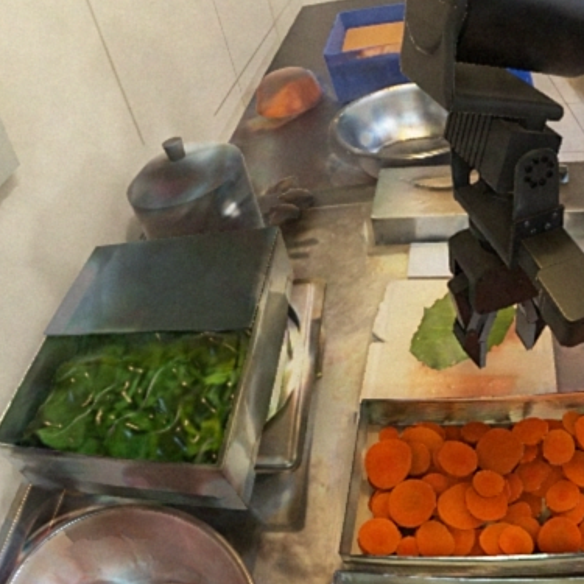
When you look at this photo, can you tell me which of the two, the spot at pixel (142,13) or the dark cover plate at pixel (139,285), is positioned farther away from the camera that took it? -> The spot at pixel (142,13)
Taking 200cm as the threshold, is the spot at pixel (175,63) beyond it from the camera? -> No
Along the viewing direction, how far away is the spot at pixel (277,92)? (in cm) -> 128.9cm
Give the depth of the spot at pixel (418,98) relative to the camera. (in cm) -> 106.4cm
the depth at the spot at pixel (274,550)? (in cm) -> 49.1cm
